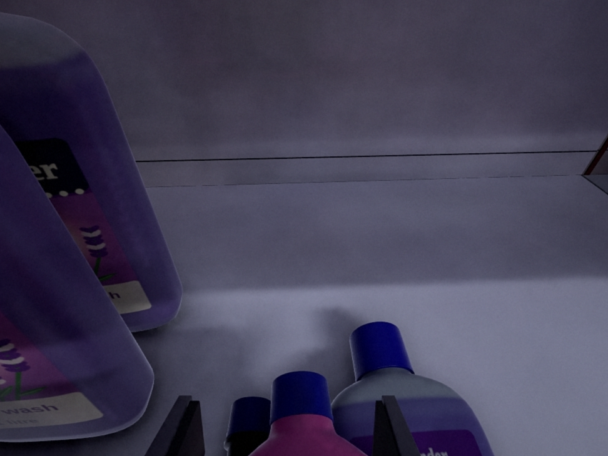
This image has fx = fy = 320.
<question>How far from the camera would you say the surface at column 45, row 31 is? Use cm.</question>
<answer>~14.4 cm</answer>
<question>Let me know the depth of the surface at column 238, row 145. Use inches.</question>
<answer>~16.0 in</answer>
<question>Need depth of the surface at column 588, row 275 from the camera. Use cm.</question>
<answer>~31.4 cm</answer>
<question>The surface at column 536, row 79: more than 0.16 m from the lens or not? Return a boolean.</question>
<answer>true</answer>
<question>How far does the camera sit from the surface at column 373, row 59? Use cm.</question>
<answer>~34.8 cm</answer>
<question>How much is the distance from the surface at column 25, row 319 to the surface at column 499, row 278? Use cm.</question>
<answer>~35.6 cm</answer>
